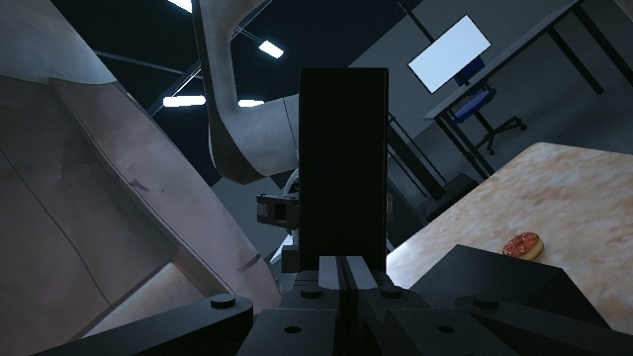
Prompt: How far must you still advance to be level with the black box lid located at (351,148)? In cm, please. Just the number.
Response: 0.8

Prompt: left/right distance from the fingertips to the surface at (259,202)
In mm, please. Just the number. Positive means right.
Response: -59

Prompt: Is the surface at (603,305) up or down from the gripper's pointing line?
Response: down

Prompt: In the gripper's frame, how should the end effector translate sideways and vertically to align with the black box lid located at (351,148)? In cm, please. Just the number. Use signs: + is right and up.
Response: (0.4, 4.5)

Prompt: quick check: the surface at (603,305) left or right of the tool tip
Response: right

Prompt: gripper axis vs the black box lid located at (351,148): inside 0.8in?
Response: no

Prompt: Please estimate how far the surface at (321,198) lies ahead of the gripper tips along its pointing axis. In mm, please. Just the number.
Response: 8

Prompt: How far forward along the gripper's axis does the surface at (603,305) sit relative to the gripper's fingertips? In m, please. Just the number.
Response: 0.280

